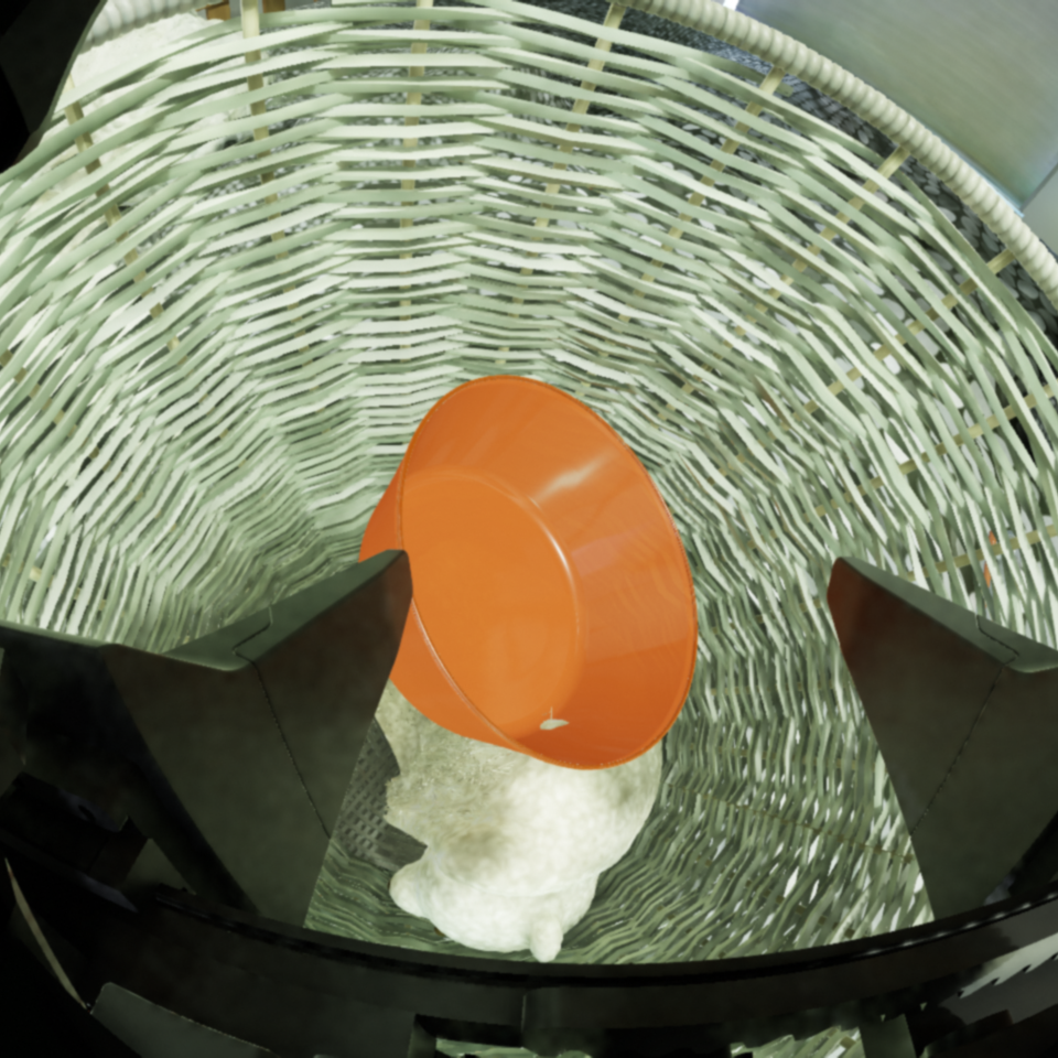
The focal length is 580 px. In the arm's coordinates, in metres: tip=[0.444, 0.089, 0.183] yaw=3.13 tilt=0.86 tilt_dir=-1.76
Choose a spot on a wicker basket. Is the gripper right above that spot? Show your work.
Wicker basket: at (273, 532)
Where the gripper would land: (550, 663)
Gap right in the picture ≈ -0.108 m
Gap up in the picture ≈ 0.037 m
Picture right, in the arm's axes = (cos(yaw), sin(yaw)) = (cos(3.13), sin(3.13)) = (-1.000, 0.012)
Picture up, in the arm's axes = (-sin(yaw), cos(yaw)) = (-0.012, -1.000)
Move = gap right * picture right + gap up * picture up = -0.108 * (-1.000, 0.012) + 0.037 * (-0.012, -1.000) = (0.108, -0.038) m
Goal = tip + move = (0.444, 0.089) + (0.108, -0.038) = (0.552, 0.051) m
Length of the move = sqrt(0.108^2 + (-0.038)^2) = 0.114 m
Lined up (within 0.02 m)? 0.114 >= 0.02, so no
